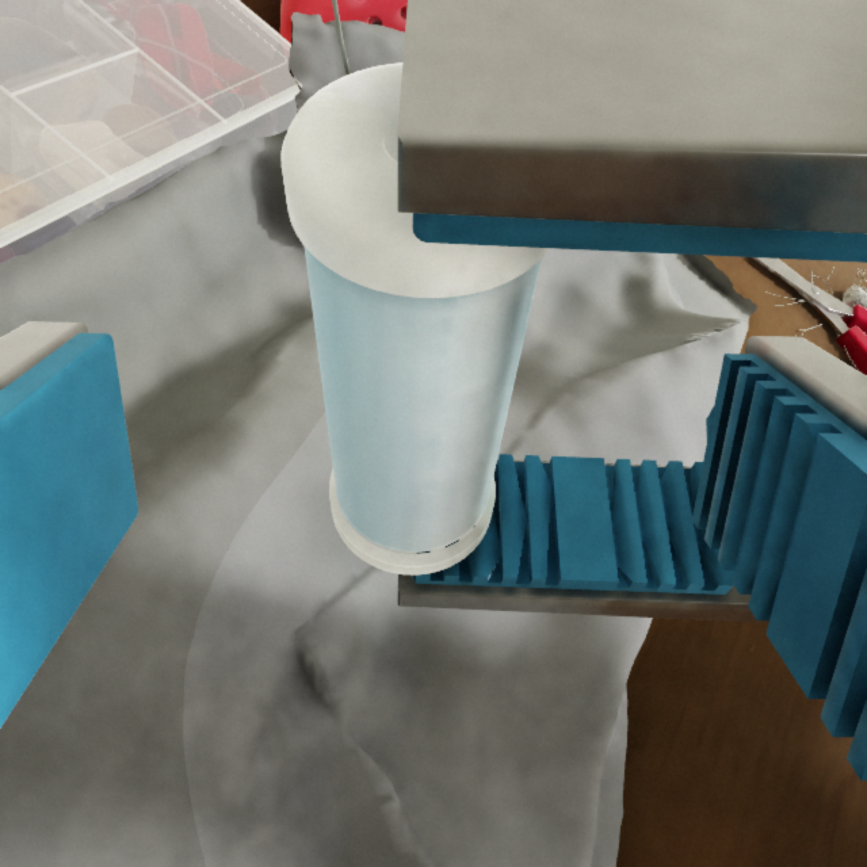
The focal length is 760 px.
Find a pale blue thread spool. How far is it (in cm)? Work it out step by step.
Location: (412, 356)
Edges: (310, 297), (540, 263)
Span in pixels = sqrt((540 - 310)**2 + (297 - 263)**2) = 232 px
Real span ~ 2.0 cm
Depth = focal length * real span / span in pixels = 760 * 2.0 / 232 = 6.6 cm
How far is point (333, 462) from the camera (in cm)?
9.3
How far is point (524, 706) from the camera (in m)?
0.199
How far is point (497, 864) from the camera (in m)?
0.185
